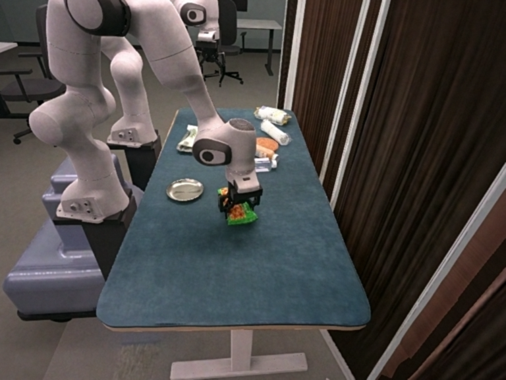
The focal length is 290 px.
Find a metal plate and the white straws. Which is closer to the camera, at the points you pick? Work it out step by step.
Metal plate: pixel (196, 189), depth ≈ 113.2 cm
White straws: pixel (276, 133), depth ≈ 146.5 cm
Compare the depths: 113.2 < 146.5
Answer: metal plate
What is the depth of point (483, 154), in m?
0.604
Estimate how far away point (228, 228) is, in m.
0.971
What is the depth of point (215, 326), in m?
0.709
